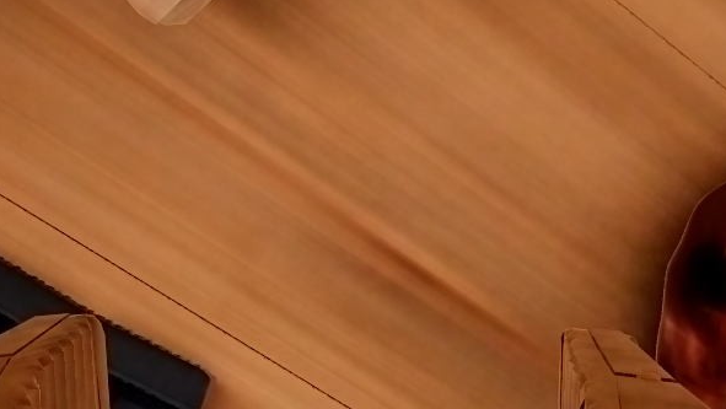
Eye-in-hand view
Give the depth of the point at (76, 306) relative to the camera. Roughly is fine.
Depth: 28 cm.

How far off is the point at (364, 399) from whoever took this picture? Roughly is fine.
Looks like 29 cm.

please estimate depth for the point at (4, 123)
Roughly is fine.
Roughly 26 cm from the viewpoint.

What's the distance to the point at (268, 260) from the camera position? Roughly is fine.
The depth is 27 cm.

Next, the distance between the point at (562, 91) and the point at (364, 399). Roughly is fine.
Around 12 cm.

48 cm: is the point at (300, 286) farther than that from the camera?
No.

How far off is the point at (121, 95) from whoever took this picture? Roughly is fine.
25 cm from the camera.

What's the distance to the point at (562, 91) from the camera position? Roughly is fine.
Estimated at 24 cm.

